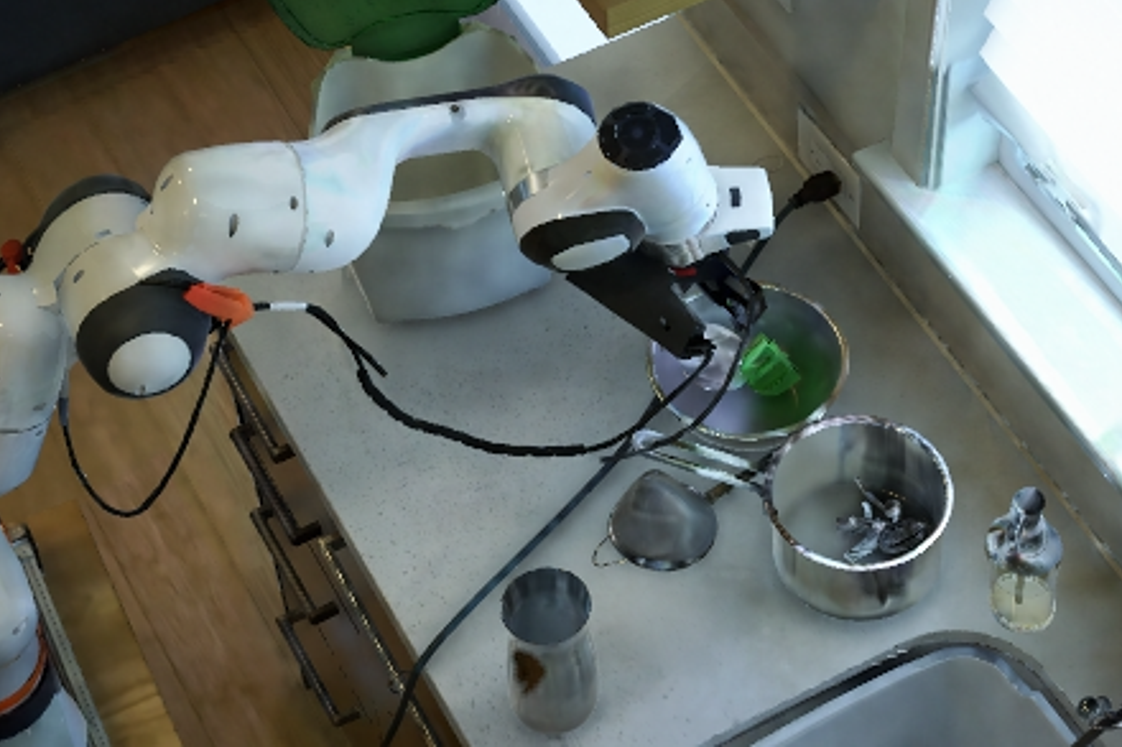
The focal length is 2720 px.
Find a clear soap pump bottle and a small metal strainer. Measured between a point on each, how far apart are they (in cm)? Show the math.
Clear soap pump bottle: pixel (1018, 600), depth ≈ 248.8 cm
Small metal strainer: pixel (664, 534), depth ≈ 259.2 cm
Offset across the image ≈ 32.4 cm
Depth offset = 259.2 - 248.8 = 10.4 cm
Distance = √(offset across the image² + depth offset²) = √(32.4² + 10.4²) = 34.0 cm
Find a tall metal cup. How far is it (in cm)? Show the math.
Pixel: (549, 605)
Edge pixels: (507, 654), (596, 646)
Size in the image = √((596 - 507)² + (654 - 646)²) = 89 px
Physical size ≈ 8.0 cm
Distance from the camera = focal length · physical size / size in the image = 2720 · 8.0 / 89 = 244.5 cm
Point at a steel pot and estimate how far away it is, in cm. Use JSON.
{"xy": [812, 455], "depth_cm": 259.6}
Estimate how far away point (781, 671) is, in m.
2.526
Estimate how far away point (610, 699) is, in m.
2.517
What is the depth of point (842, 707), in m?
2.532
